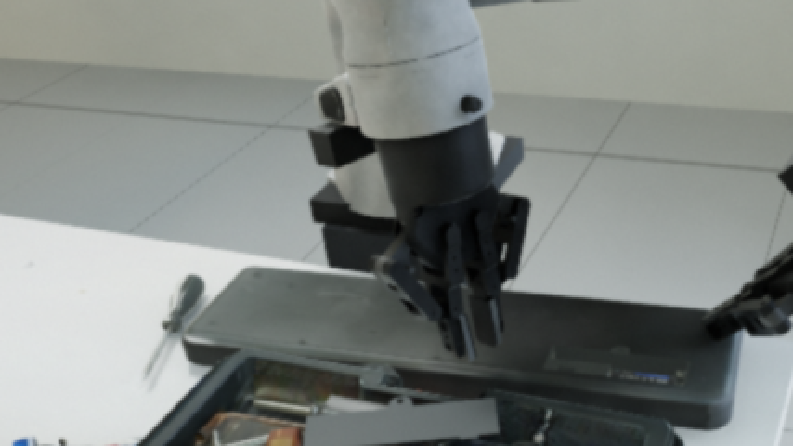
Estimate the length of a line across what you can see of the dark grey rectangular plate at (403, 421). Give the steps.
Actual span ≈ 10.7 cm
Opposite edges: (304, 431), (495, 412)
Span in pixels = √((495 - 304)² + (431 - 412)²) = 192 px
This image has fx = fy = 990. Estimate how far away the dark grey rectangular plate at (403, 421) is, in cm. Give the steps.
Distance = focal length · actual span / span in pixels = 990 · 10.7 / 192 = 55.2 cm
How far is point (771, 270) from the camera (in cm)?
71.3
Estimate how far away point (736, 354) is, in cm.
76.7
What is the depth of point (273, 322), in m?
0.845
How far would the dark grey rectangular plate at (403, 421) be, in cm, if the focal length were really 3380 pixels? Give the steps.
Distance = focal length · actual span / span in pixels = 3380 · 10.7 / 192 = 188.4 cm
